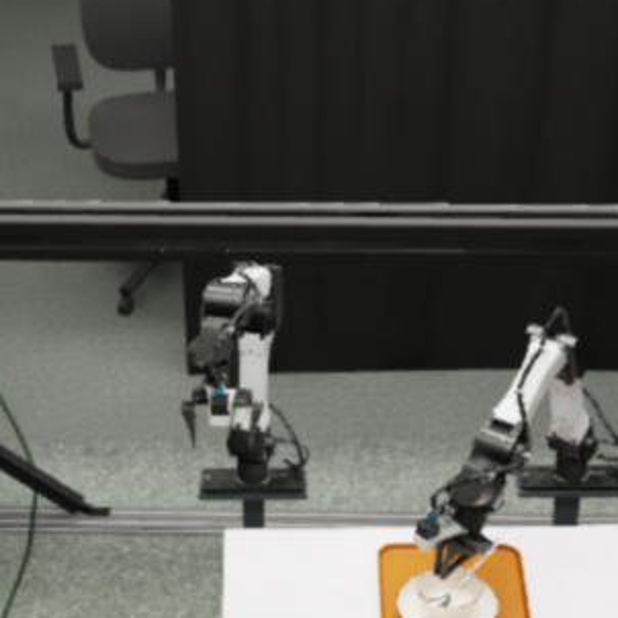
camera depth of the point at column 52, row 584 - 4.1m
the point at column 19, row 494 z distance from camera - 4.4m
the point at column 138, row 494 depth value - 4.4m
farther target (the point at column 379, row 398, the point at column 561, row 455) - the point at column 379, row 398
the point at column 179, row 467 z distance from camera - 4.5m
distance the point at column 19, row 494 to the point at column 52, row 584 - 0.4m
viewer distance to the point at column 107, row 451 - 4.6m
